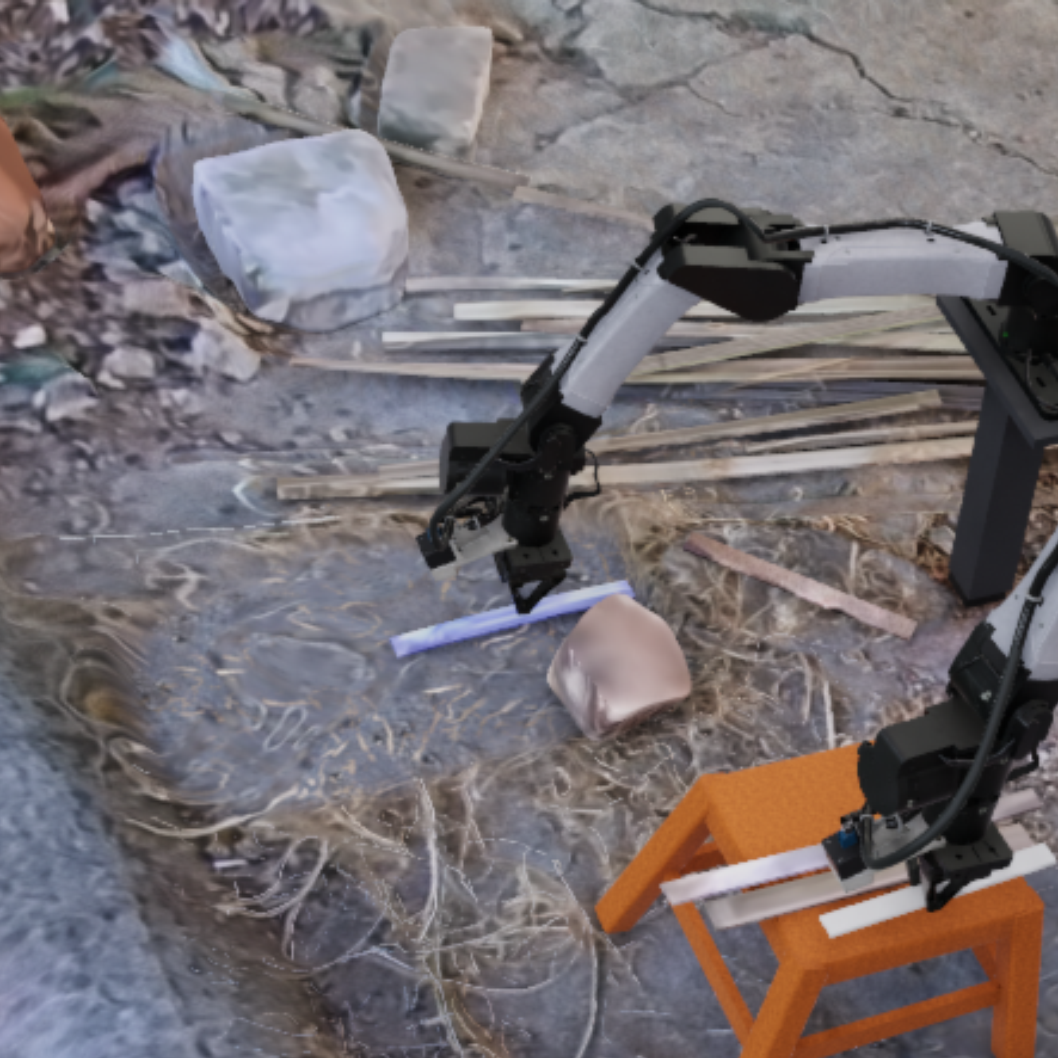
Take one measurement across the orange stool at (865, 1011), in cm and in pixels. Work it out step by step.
Real size ~ 27.9 cm
Endpoints: (731, 1022), (1038, 998)
Apparent size = sqrt((1038 - 731)**2 + (1022 - 998)**2) = 308 px
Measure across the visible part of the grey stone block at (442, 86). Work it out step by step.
Real size ~ 14.0 cm
Endpoints: (384, 73), (489, 97)
Apparent size = sqrt((489 - 384)**2 + (97 - 73)**2) = 108 px
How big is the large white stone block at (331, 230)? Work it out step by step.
Real size ~ 22.9 cm
Endpoints: (216, 257), (405, 213)
Apparent size = sqrt((405 - 216)**2 + (257 - 213)**2) = 194 px
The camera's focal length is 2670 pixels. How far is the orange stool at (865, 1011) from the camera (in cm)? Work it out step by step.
Depth = focal length * real size / apparent size = 2670 * 27.9 / 308 = 241.9 cm
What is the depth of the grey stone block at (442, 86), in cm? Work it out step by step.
Depth = focal length * real size / apparent size = 2670 * 14.0 / 108 = 346.1 cm
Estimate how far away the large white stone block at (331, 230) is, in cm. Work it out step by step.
Depth = focal length * real size / apparent size = 2670 * 22.9 / 194 = 315.2 cm
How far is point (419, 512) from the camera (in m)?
2.895
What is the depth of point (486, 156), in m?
3.331
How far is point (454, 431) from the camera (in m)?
2.584
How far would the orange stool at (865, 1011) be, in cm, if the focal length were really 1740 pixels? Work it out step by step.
Depth = focal length * real size / apparent size = 1740 * 27.9 / 308 = 157.6 cm
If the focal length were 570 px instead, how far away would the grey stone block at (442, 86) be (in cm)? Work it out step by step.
Depth = focal length * real size / apparent size = 570 * 14.0 / 108 = 73.9 cm
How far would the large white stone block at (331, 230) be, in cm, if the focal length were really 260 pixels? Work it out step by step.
Depth = focal length * real size / apparent size = 260 * 22.9 / 194 = 30.7 cm
